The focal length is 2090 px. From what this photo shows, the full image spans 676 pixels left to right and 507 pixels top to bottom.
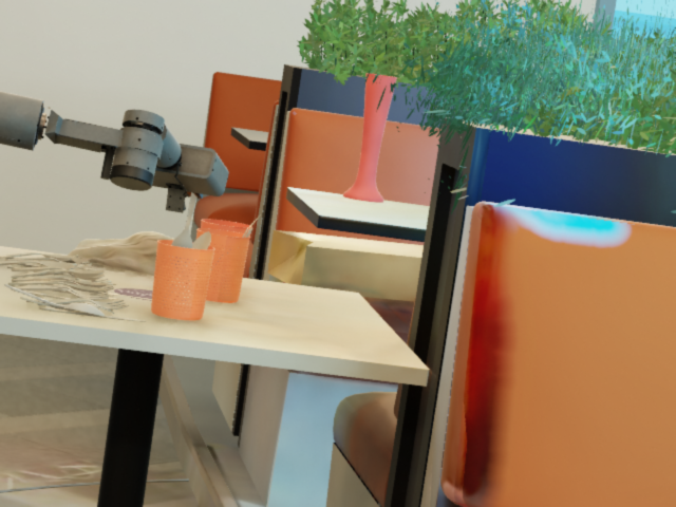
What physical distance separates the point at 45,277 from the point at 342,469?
0.751m

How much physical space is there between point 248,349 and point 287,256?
2.016 m

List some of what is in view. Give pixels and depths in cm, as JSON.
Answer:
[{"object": "orange mesh cup", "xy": [187, 312], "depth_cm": 315.1}]

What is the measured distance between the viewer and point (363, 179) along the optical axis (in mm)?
4650

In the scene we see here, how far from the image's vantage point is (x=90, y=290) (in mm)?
3262

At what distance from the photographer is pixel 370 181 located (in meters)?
4.651

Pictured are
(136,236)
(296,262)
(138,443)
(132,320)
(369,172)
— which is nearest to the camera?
(132,320)

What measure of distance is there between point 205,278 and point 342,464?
768 millimetres

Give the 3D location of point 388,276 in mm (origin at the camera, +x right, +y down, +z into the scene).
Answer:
(118, 53, 4906)

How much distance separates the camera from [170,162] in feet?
9.856

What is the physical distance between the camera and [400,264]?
16.115ft

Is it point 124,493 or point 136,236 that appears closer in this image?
point 124,493

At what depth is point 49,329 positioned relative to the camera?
2.955 m

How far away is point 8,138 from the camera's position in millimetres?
2862

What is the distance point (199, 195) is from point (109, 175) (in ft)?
1.031

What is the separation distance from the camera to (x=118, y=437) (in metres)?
3.356

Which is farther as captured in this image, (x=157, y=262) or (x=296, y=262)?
(x=296, y=262)

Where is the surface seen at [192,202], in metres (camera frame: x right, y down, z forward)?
(-0.222, -0.078, 3.186)
